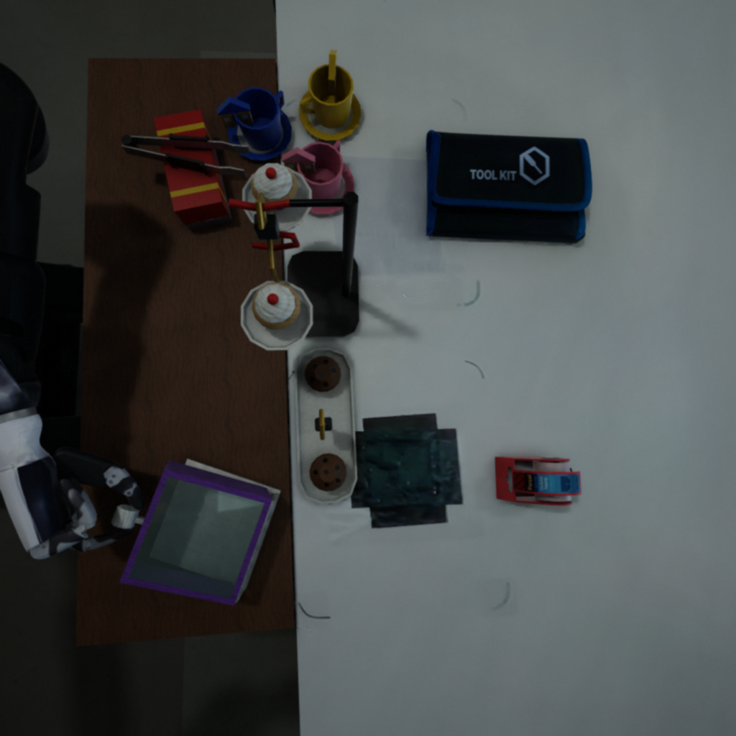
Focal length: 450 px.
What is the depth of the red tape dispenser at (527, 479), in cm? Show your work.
Physical size ≈ 10.8 cm
Opposite edges: (496, 478), (580, 482)
Size in the image = √((580 − 496)² + (482 − 478)²) = 84 px
Distance from the camera = focal length × physical size / size in the image = 450 × 10.8 / 84 = 57.9 cm
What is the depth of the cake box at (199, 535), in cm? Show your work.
Physical size ≈ 16.7 cm
Opposite edges: (116, 507), (257, 555)
Size in the image = √((257 − 116)² + (555 − 507)²) = 149 px
Distance from the camera = focal length × physical size / size in the image = 450 × 16.7 / 149 = 50.4 cm
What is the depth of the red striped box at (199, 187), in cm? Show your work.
Physical size ≈ 7.1 cm
Opposite edges: (170, 194), (221, 183)
Size in the image = √((221 − 170)² + (194 − 183)²) = 52 px
Distance from the camera = focal length × physical size / size in the image = 450 × 7.1 / 52 = 61.4 cm
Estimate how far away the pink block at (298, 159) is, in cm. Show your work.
Physical size ≈ 4.3 cm
Opposite edges: (285, 153), (314, 168)
Size in the image = √((314 − 285)² + (168 − 153)²) = 33 px
Distance from the camera = focal length × physical size / size in the image = 450 × 4.3 / 33 = 58.6 cm
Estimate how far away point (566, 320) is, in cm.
67.2
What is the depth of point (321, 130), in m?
0.68
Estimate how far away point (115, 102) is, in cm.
66.8
